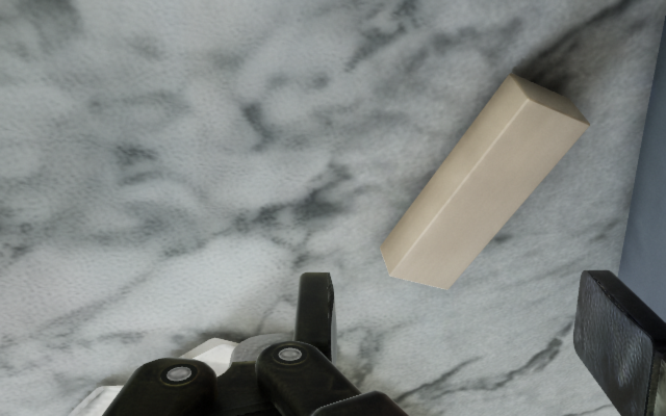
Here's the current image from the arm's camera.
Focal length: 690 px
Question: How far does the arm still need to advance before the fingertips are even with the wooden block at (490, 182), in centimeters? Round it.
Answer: Approximately 4 centimeters.

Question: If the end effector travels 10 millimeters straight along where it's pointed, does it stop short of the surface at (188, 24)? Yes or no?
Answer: Yes.

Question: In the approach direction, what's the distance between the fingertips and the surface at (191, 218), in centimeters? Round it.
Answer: Approximately 5 centimeters.

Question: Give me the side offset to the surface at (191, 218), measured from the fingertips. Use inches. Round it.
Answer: 3 inches left.

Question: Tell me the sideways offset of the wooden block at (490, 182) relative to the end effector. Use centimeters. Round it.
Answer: 2 centimeters right.

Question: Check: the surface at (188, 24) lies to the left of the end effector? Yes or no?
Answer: Yes.

